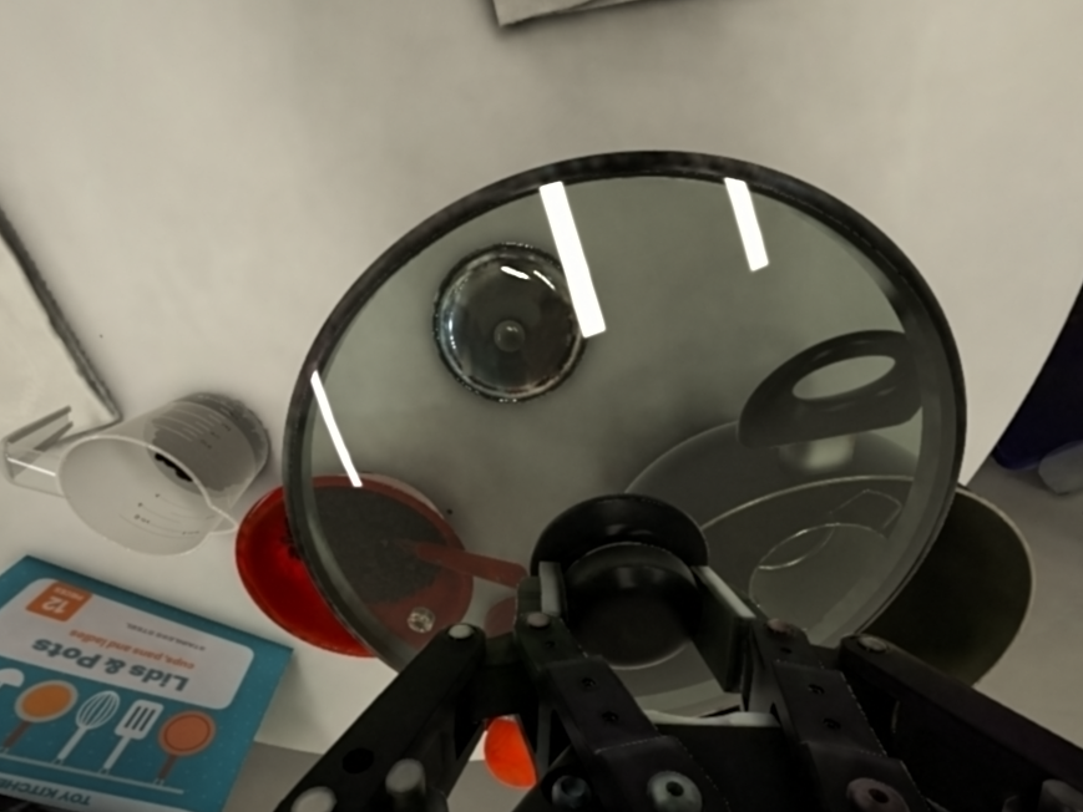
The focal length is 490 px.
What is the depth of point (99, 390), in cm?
32.7
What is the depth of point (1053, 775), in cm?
7.6
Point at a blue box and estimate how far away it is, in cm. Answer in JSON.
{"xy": [55, 731], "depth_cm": 32.9}
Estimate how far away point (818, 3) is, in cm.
22.9
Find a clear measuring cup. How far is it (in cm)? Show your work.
Position in the image: (111, 483)
Opposite edges: (129, 418), (143, 555)
Size in the image = sqrt((143 - 129)**2 + (555 - 418)**2) = 138 px
Actual size ~ 8.4 cm
Distance from the camera = focal length * actual size / size in the image = 490 * 8.4 / 138 = 29.8 cm
